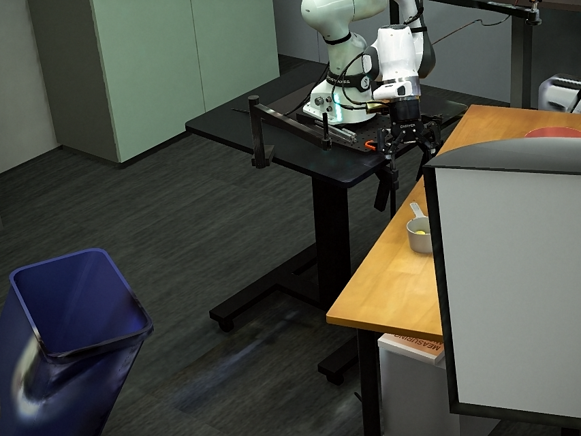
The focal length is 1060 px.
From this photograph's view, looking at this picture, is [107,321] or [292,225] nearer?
[107,321]

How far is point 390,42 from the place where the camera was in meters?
2.53

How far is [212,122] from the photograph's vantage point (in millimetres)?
3229

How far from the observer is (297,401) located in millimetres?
3242

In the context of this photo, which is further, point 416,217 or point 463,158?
point 416,217

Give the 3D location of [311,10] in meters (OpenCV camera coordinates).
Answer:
(0.057, -0.563, 2.885)

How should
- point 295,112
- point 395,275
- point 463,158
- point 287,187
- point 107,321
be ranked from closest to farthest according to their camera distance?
point 463,158, point 395,275, point 107,321, point 295,112, point 287,187

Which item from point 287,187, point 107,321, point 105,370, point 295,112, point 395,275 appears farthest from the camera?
point 287,187

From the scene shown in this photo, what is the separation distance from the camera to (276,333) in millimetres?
3573

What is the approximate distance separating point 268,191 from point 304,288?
94.7cm

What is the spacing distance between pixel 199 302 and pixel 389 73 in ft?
4.95

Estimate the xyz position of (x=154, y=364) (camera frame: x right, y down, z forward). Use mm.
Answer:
(-445, 477, 3476)

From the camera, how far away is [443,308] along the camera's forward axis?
1207mm

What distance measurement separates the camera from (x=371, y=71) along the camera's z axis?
2.61 metres

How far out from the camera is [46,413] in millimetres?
2551

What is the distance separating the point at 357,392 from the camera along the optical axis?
325.8 centimetres

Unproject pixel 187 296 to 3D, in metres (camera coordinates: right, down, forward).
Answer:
(-0.369, 0.283, 3.825)

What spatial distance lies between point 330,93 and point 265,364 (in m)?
0.93

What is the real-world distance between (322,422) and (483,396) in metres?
1.89

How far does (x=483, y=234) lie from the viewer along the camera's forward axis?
3.672 feet

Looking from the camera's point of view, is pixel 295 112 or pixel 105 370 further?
pixel 295 112

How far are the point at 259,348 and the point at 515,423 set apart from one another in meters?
0.89

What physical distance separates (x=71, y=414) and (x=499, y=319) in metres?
1.62
